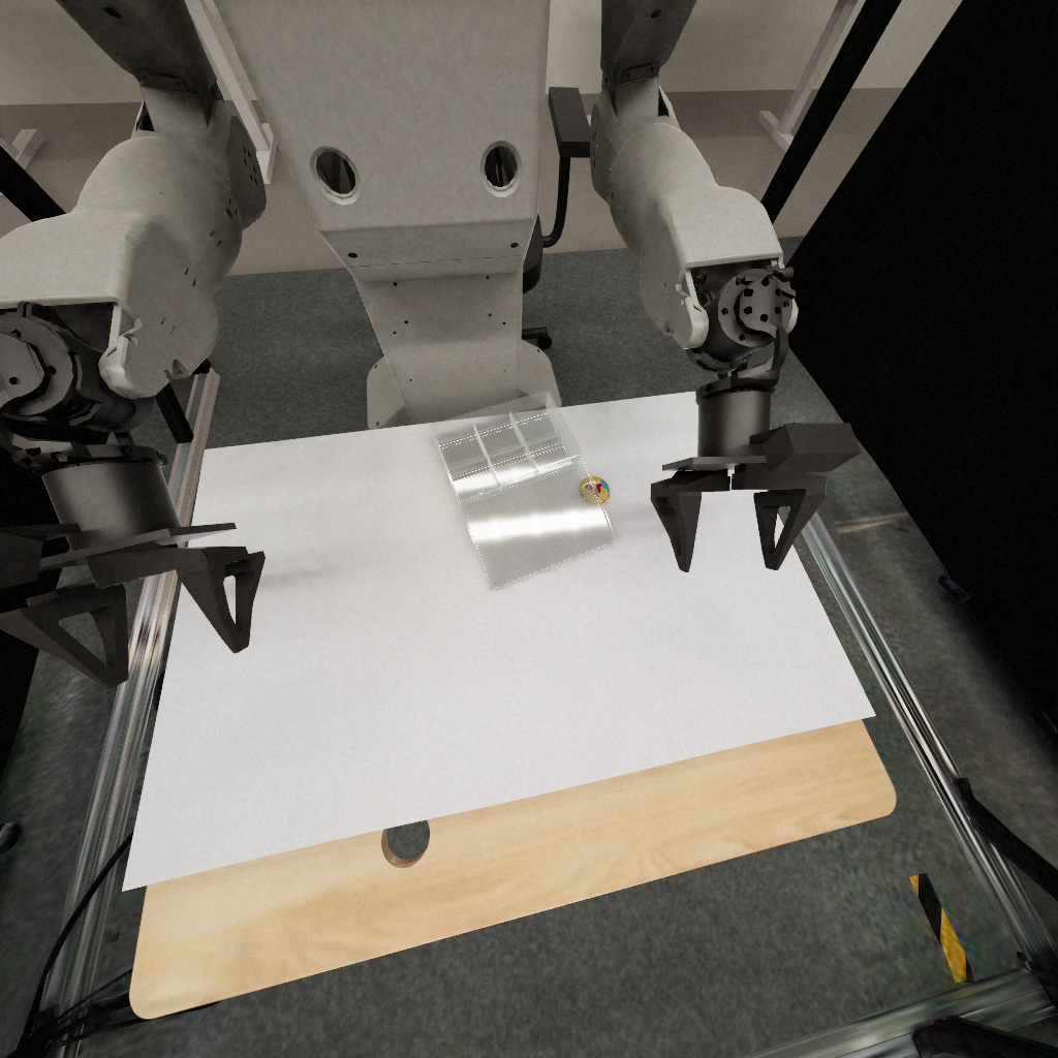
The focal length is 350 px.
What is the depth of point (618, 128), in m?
0.443
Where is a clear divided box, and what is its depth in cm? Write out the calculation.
Position in the image: (527, 514)
Edges: (493, 405), (555, 569)
Apparent span = √((555 - 493)² + (569 - 405)²) = 175 px
Physical span ≈ 25.2 cm
Depth = focal length · physical span / apparent span = 350 · 25.2 / 175 = 50.4 cm
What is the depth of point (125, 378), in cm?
24.5
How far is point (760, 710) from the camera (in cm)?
40.8
